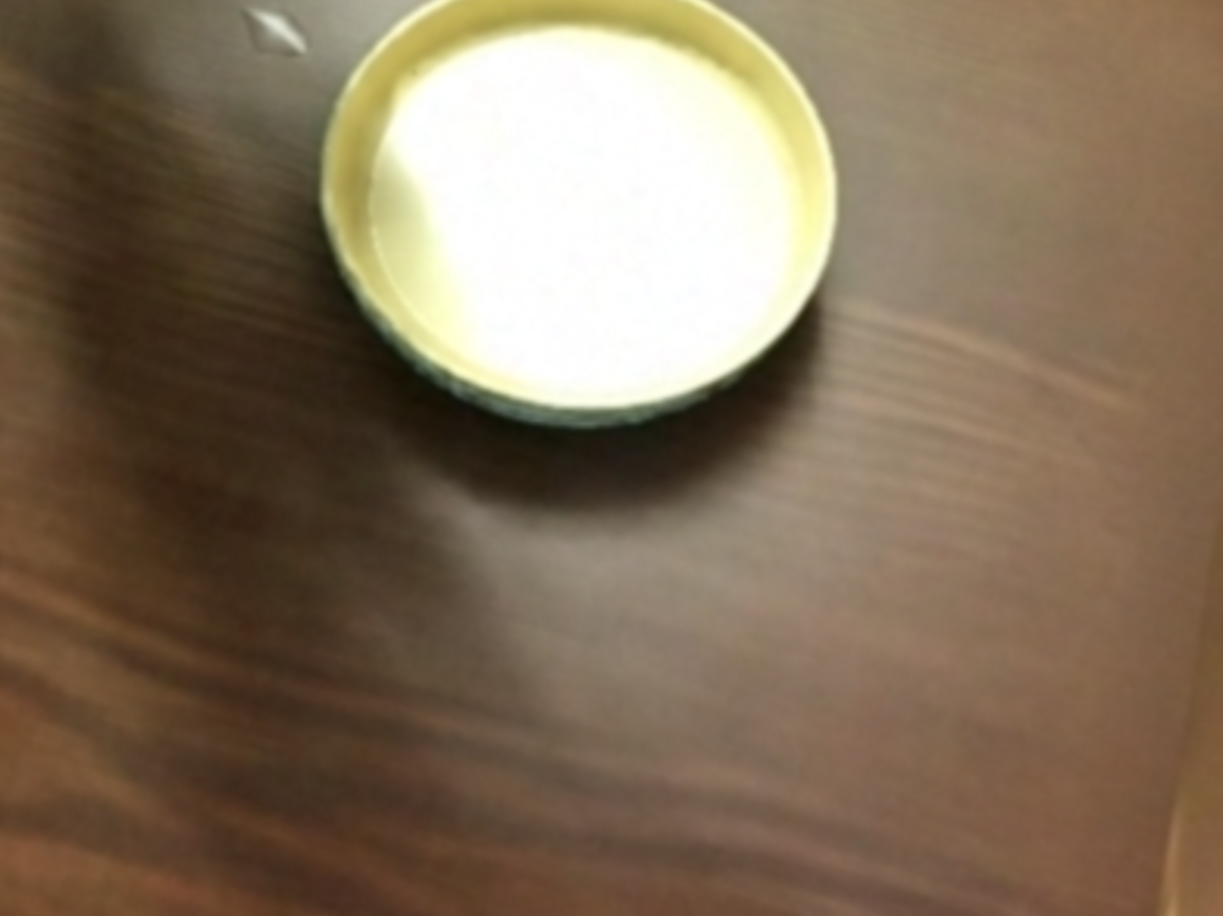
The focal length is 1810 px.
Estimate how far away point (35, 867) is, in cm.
59.2
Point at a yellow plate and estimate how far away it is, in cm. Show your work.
Position in the image: (639, 176)
Edge pixels: (325, 189), (835, 189)
Apparent size = 835 − 325 = 510 px
Actual size ≈ 18.7 cm
Depth = focal length × actual size / apparent size = 1810 × 18.7 / 510 = 66.4 cm
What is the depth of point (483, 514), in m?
0.64
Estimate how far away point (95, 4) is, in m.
0.72
